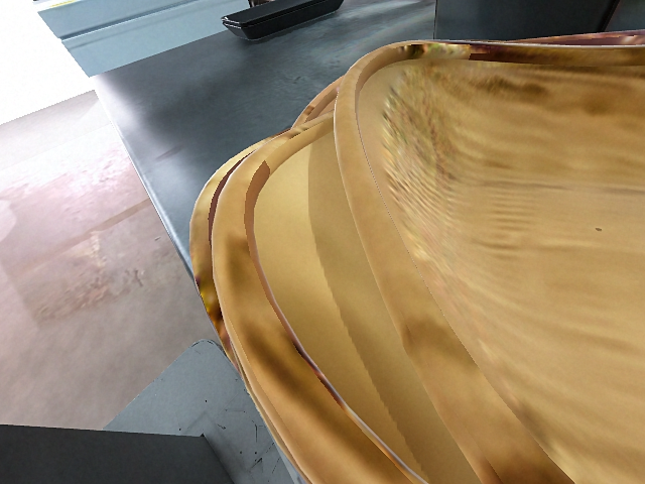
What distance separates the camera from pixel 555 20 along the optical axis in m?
0.13

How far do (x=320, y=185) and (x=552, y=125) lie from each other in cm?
9.8

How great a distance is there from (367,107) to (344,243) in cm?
4.8

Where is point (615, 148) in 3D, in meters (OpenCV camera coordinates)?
(0.107, -0.034, 0.091)

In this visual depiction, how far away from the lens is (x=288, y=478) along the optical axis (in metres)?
0.47

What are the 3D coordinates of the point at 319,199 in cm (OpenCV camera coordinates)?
(-0.1, -1.1, 6.7)

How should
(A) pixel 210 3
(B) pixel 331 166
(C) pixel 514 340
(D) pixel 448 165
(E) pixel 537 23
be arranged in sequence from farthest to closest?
(A) pixel 210 3 → (E) pixel 537 23 → (D) pixel 448 165 → (B) pixel 331 166 → (C) pixel 514 340

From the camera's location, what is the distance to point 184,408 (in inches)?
22.65

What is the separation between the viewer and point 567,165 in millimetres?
95

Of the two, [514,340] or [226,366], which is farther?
[226,366]

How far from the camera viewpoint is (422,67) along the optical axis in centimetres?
10.2

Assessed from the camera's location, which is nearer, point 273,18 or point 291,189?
point 291,189

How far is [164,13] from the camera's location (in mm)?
872

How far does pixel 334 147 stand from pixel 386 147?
17 millimetres

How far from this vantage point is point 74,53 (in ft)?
2.61

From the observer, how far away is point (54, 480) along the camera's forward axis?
24.5 centimetres

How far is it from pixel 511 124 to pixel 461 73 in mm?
29

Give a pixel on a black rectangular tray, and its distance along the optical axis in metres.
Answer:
(312, 10), 0.430 metres
